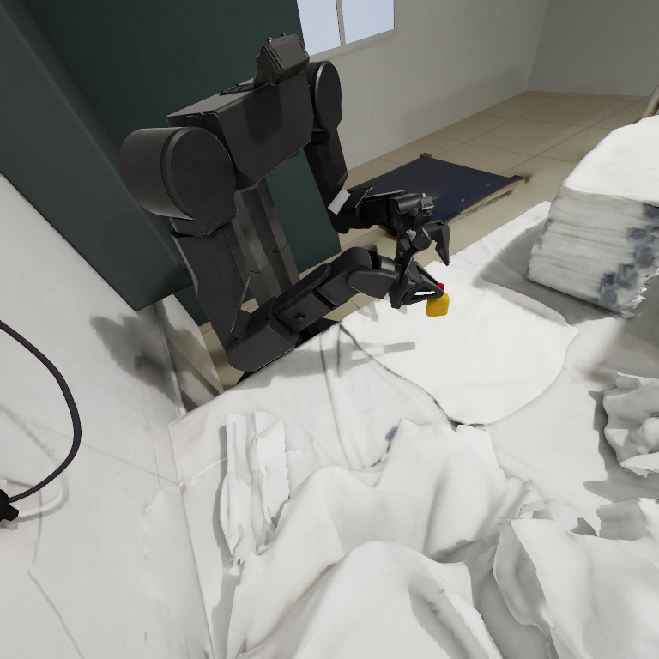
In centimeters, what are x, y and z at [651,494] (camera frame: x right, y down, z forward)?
(49.4, 25.3, 44.2)

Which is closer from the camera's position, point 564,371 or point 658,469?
point 658,469

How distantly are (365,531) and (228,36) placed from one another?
5.937 feet

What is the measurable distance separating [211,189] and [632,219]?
29.51 inches

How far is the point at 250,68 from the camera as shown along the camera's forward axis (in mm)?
1321

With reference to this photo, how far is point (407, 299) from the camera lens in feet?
1.801

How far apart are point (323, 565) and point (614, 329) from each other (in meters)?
0.752

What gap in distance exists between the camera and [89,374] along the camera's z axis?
0.516m

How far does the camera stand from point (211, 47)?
121.8 cm

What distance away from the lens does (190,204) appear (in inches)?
15.82

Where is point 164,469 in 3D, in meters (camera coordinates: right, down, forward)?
(-0.328, 0.278, 0.572)

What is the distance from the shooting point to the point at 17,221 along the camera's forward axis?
0.574 metres

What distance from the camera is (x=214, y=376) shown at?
1.557 m

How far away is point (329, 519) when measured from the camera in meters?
0.432

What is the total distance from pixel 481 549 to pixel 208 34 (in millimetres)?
1844

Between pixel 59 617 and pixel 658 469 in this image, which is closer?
pixel 59 617
